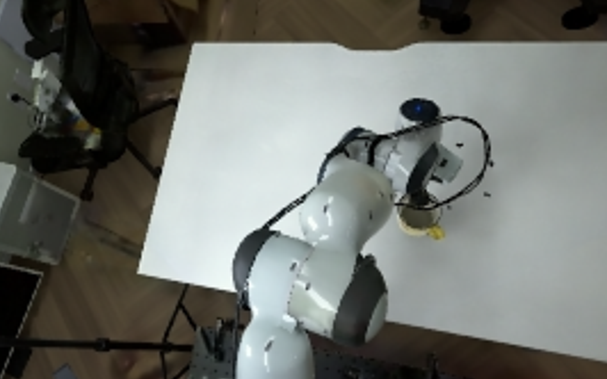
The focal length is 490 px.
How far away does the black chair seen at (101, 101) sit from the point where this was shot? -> 1.68 m
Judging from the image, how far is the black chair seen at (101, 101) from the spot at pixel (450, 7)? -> 1.44 m
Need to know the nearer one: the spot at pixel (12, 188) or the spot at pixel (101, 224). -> The spot at pixel (12, 188)
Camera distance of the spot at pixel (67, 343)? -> 1.03 m
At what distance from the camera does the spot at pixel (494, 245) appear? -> 1.32 m
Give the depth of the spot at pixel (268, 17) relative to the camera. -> 2.49 m
